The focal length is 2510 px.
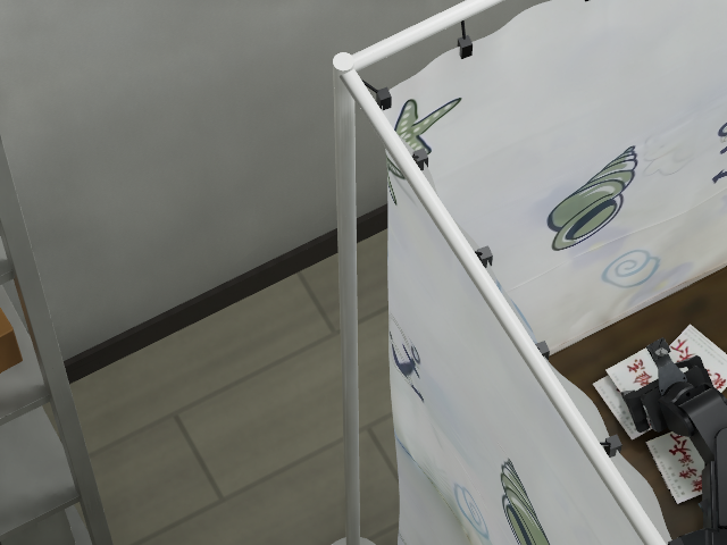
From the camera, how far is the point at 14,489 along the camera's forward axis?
408.0 centimetres

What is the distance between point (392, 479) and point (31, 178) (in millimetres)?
999

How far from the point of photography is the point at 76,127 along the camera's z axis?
3985 mm

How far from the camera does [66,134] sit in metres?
3.987

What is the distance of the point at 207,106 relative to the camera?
414.1 cm

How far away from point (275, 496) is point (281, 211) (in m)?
0.526

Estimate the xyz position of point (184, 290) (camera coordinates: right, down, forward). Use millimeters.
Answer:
(-333, 33, 4679)

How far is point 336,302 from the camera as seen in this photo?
4810 millimetres

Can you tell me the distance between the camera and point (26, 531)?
14.022 feet

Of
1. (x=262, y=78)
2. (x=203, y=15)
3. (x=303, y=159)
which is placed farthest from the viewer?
(x=303, y=159)

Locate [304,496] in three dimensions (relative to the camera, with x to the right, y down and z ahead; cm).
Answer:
(-10.8, 41.4, 463.8)

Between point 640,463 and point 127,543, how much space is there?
1.142 meters

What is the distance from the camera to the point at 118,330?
4.682 m

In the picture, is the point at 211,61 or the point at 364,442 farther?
the point at 364,442

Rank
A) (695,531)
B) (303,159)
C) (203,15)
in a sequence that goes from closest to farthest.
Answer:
(695,531) → (203,15) → (303,159)

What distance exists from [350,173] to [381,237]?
169.8 cm

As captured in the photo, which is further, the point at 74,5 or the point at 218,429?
the point at 218,429

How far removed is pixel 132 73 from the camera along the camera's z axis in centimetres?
393.2

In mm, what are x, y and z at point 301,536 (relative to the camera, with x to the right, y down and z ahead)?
(-113, 484, 4604)

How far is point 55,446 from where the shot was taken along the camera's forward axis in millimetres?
4113

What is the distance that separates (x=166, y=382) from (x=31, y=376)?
1037mm

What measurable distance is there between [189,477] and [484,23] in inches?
39.74

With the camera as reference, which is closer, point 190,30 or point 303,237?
point 190,30
